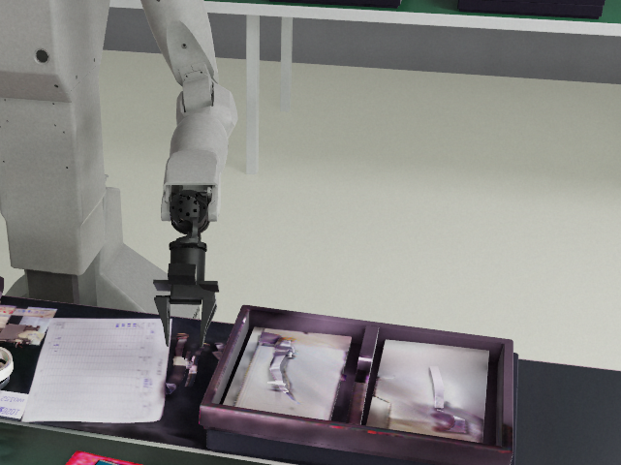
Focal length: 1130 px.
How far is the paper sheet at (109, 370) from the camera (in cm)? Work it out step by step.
Physical size ≈ 21.1 cm
Edge pixels: (34, 369), (166, 371)
Size in pixels = √((166 − 34)² + (371 − 369)²) = 132 px
Depth = focal length × physical size ÷ size in pixels = 1130 × 21.1 ÷ 132 = 180.6 cm
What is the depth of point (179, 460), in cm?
161.2
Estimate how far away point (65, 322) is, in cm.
193.1
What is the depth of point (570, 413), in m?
1.684
